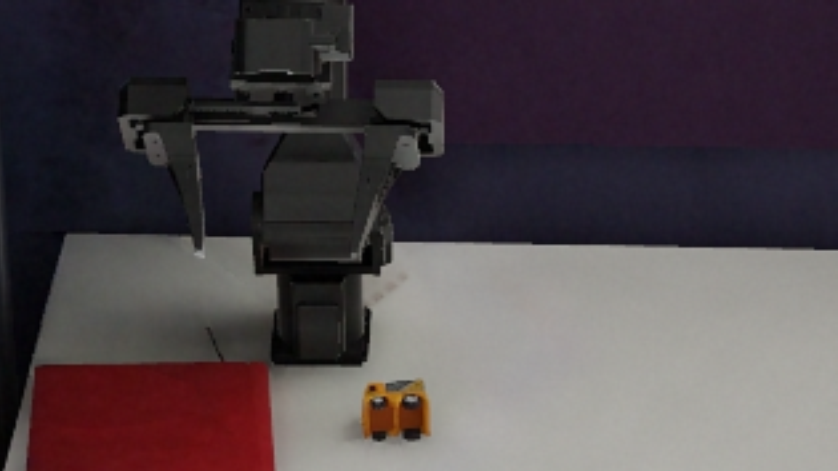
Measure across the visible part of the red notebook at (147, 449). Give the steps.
Physical span ≈ 15.9 cm
Edges: (27, 452), (273, 447)
Span in the image = √((273 − 27)² + (452 − 447)²) = 246 px
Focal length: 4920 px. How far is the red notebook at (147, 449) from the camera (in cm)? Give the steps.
Distance = focal length × physical span ÷ span in the image = 4920 × 15.9 ÷ 246 = 318.0 cm
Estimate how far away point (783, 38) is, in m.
3.314
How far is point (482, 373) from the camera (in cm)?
324.8
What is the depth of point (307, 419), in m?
3.210
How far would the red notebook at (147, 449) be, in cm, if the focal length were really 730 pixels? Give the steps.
Distance = focal length × physical span ÷ span in the image = 730 × 15.9 ÷ 246 = 47.2 cm
